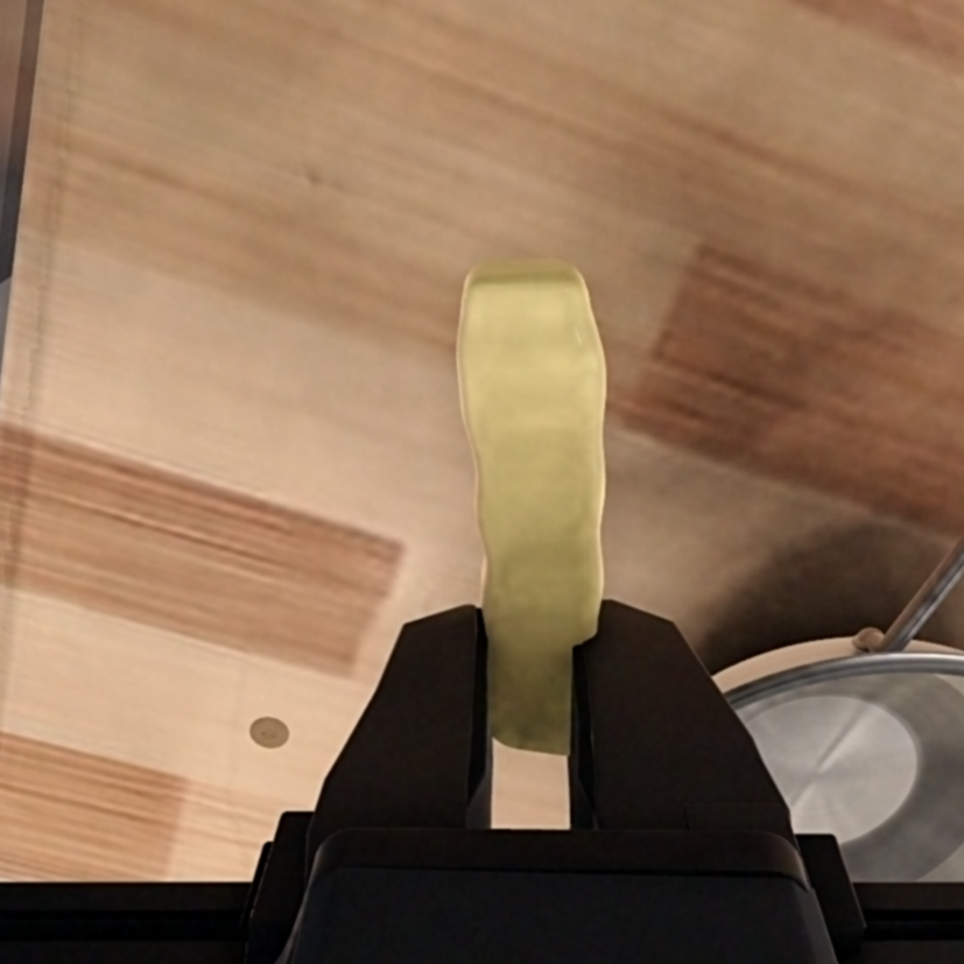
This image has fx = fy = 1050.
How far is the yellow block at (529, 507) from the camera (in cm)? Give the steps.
Physical size ≈ 1.3 cm
Endpoints: (474, 507), (602, 507)
Size in the image = 602 − 474 = 128 px
Depth = focal length × physical size ÷ size in the image = 1050 × 1.3 ÷ 128 = 10.7 cm
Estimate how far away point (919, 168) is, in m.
0.14
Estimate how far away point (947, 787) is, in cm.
19.1
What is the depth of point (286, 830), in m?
0.09
